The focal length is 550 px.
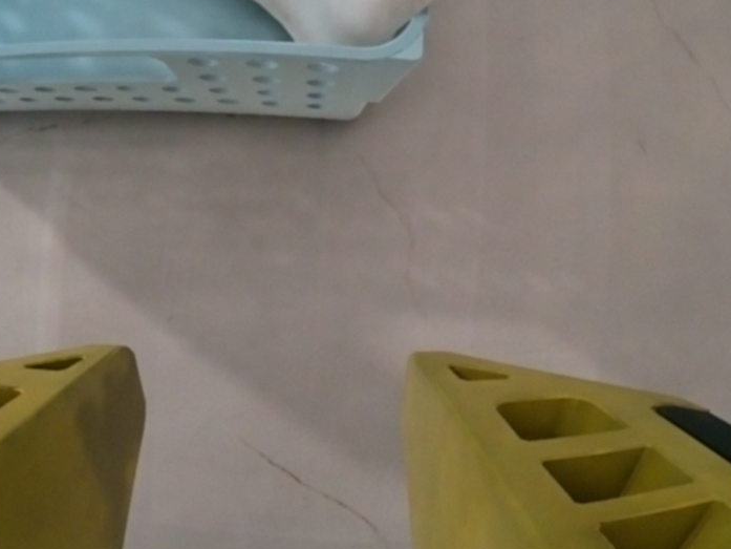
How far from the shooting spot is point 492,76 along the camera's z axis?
207 millimetres

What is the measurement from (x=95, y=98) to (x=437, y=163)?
0.417ft

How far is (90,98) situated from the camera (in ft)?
0.536

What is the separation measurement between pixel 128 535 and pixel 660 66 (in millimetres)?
308

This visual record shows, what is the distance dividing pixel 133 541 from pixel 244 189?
0.149 m

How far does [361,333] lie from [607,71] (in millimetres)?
153

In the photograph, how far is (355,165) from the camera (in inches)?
7.91

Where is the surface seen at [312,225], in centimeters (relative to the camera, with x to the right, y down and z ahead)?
(-1.9, -1.8, 19.9)

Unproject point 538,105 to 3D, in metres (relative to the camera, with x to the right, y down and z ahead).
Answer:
(0.071, -0.068, 0.209)

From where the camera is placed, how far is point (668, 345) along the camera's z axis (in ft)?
0.716

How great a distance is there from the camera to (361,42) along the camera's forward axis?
12.7 cm

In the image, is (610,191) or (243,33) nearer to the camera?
(243,33)

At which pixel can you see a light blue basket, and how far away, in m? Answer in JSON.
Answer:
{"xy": [33, 33], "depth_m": 0.181}

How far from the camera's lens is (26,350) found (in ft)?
0.613

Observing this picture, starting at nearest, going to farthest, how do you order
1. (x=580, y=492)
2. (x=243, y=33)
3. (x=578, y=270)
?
(x=580, y=492), (x=243, y=33), (x=578, y=270)

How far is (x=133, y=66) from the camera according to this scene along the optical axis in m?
0.187

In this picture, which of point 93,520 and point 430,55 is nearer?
point 93,520

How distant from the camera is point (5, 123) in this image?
18.4cm
